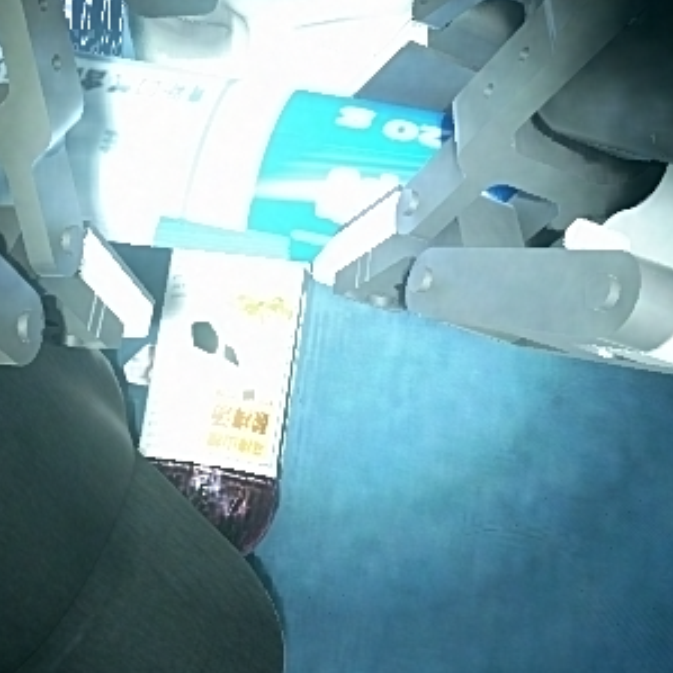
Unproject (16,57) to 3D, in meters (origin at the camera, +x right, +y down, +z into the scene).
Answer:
(-0.045, -0.040, 0.145)

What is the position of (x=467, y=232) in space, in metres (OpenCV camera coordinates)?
(0.022, -0.018, 0.192)

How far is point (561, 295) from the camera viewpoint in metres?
0.153

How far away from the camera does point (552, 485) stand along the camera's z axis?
53.6 cm

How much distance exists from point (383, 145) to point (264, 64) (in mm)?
161

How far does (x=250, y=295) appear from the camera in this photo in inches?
18.18

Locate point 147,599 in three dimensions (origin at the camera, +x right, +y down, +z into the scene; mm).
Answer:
(-70, 96, 391)

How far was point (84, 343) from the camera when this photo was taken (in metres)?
0.198

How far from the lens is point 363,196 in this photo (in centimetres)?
22.6

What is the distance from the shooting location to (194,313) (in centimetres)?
46.1

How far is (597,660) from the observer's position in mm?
510

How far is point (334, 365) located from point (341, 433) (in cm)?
3.4

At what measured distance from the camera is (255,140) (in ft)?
0.747

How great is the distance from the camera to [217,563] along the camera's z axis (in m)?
0.414

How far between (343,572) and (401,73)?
32.0 cm
